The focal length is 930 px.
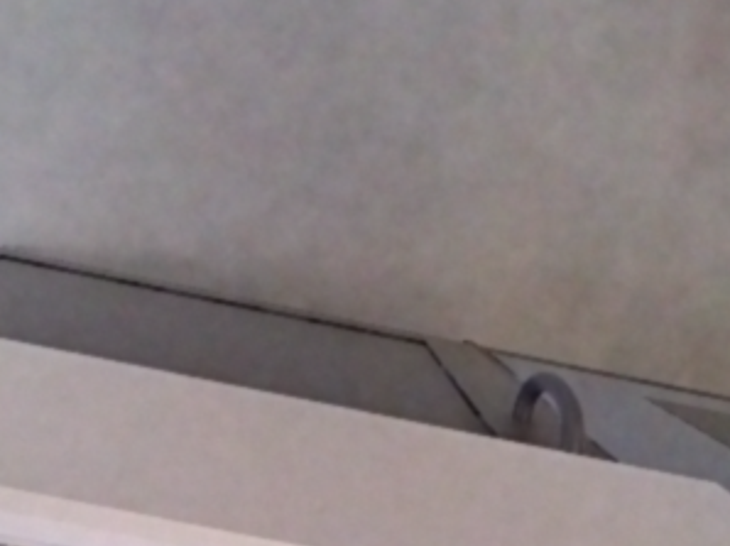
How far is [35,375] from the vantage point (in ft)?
0.644

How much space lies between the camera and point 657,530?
0.588 ft

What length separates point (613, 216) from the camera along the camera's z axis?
2.198 feet

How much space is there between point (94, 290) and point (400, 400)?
22.1 cm

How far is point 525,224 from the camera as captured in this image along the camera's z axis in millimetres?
668

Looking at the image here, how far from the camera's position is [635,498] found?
0.201 meters

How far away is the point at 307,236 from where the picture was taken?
0.662 meters

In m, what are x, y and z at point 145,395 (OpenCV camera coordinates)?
(-0.047, 0.026, 0.200)

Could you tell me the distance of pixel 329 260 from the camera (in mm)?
664

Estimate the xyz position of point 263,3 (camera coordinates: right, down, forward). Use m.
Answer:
(-0.071, -0.188, 0.651)

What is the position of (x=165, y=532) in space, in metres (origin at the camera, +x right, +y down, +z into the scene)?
(-0.028, 0.036, 0.128)

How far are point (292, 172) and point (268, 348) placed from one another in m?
0.245

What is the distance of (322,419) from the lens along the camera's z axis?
213 millimetres

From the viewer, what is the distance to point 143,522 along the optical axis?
0.420 feet
